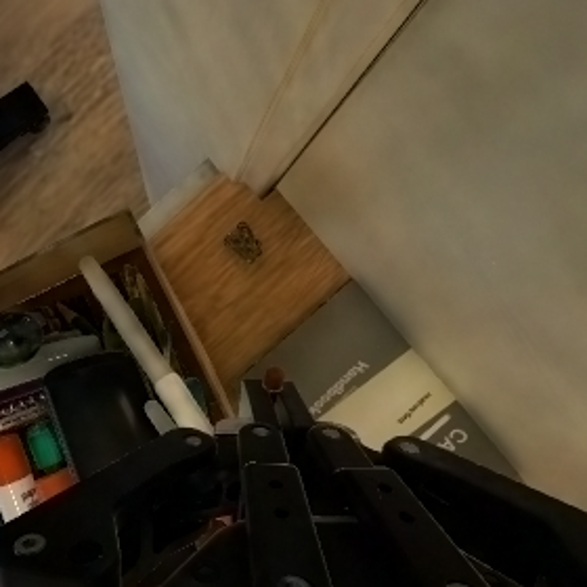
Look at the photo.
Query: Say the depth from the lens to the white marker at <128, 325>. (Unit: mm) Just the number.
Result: 263
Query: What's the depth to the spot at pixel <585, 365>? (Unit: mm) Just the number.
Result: 239
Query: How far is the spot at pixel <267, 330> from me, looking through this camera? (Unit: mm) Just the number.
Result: 365
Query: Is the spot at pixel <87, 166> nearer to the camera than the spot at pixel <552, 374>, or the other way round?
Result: spot at pixel <552, 374>
